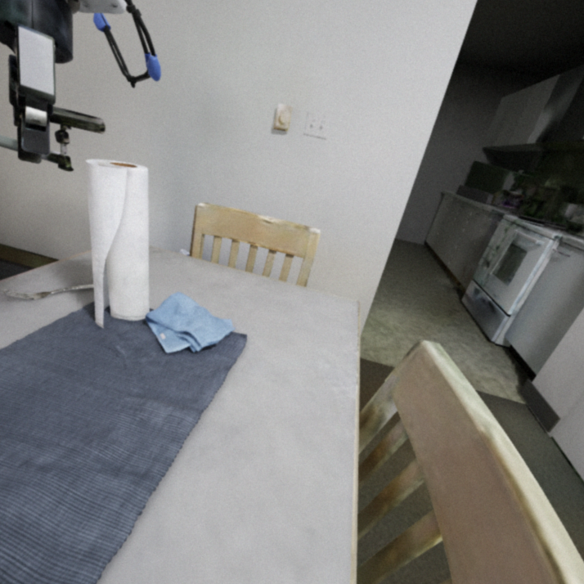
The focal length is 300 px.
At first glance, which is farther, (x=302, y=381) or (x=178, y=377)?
(x=302, y=381)

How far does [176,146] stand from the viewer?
1.620 m

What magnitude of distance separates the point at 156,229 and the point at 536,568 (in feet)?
6.538

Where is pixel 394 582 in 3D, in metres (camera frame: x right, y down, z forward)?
(0.309, 0.876, 0.936)

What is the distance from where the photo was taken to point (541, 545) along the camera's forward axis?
0.782ft

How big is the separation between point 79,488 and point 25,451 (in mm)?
85

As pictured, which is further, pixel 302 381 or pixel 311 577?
pixel 302 381

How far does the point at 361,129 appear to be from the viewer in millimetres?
1424

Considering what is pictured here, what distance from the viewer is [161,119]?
1576 mm

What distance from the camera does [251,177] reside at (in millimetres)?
1608

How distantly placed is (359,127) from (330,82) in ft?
0.774

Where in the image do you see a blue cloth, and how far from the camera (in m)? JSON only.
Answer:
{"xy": [170, 321], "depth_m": 0.561}

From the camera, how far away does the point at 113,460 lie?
1.134 feet

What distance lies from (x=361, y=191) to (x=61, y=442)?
1498 millimetres

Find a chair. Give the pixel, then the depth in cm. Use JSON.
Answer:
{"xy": [471, 450], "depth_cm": 33.2}

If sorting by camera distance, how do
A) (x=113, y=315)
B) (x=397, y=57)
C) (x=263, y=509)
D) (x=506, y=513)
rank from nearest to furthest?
(x=506, y=513) → (x=263, y=509) → (x=113, y=315) → (x=397, y=57)

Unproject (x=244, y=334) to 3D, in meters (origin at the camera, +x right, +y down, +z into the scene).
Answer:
(-0.096, 0.085, 0.619)

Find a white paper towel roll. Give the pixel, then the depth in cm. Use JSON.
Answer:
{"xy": [112, 269], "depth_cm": 52.7}

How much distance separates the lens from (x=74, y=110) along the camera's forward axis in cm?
164.6

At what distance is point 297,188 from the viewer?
1.586 metres
